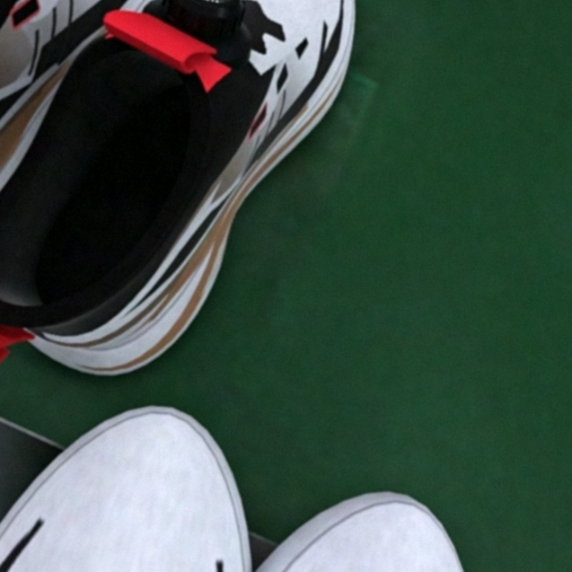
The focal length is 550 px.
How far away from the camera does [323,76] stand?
0.279 m

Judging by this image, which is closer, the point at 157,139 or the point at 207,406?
the point at 157,139

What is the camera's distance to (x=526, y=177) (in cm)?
32.7

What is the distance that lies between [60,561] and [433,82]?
0.303 metres

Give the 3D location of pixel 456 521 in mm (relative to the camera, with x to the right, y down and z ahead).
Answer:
(80, 107, 284)

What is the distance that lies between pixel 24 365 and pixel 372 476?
171mm

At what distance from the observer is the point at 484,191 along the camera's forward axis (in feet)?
1.053

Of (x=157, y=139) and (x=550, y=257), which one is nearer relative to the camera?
(x=157, y=139)

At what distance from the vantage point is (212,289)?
28.8 centimetres

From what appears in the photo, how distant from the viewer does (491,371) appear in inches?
11.83

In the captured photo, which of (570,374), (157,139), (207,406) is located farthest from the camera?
(570,374)

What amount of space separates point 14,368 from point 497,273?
0.252 m

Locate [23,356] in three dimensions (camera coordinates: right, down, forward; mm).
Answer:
(-123, 30, 270)

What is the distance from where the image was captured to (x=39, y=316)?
16.6 cm

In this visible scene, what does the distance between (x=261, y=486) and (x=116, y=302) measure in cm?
12.8

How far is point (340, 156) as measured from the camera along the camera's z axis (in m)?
0.313

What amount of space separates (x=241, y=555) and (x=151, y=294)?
0.092 meters

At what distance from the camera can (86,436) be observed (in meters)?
0.196

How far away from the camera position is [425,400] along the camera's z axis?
0.293 m

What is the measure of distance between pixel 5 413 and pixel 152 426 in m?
0.112

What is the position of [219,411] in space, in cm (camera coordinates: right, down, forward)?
(-3.1, 5.7, 27.8)

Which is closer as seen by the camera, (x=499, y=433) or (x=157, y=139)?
(x=157, y=139)

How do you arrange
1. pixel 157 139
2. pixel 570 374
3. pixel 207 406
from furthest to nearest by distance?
pixel 570 374
pixel 207 406
pixel 157 139
